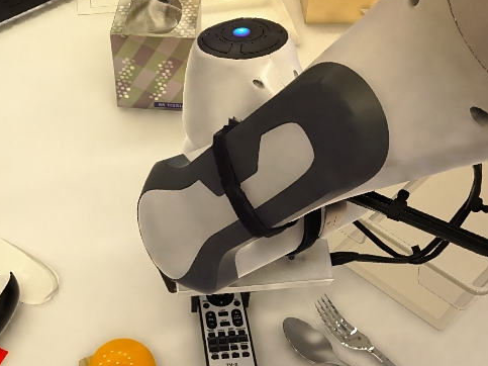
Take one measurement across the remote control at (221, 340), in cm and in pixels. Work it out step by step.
Physical size: about 5.0 cm
Edges: (203, 343), (251, 336)
Apparent size = sqrt((251 - 203)^2 + (343 - 336)^2) = 49 px
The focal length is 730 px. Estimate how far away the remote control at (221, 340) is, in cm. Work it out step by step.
Distance = focal length * physical size / apparent size = 730 * 5.0 / 49 = 74.5 cm
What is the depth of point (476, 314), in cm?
80.3
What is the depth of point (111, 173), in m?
0.971
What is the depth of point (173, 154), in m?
0.993
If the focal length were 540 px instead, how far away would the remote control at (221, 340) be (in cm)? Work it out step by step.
Distance = focal length * physical size / apparent size = 540 * 5.0 / 49 = 55.1 cm
